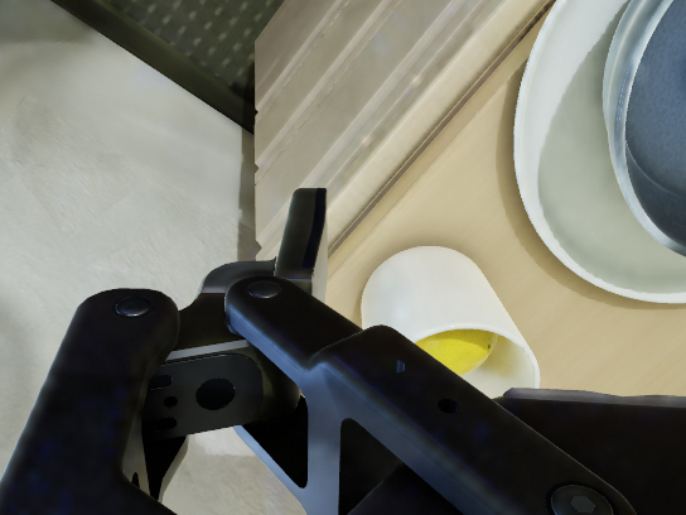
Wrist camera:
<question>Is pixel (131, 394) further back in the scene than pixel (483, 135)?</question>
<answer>Nope</answer>
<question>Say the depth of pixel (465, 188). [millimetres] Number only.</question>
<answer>455</answer>
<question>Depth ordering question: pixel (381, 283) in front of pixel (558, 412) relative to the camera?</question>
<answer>Nope</answer>
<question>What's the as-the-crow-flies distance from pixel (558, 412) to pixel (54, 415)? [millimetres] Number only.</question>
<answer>61</answer>
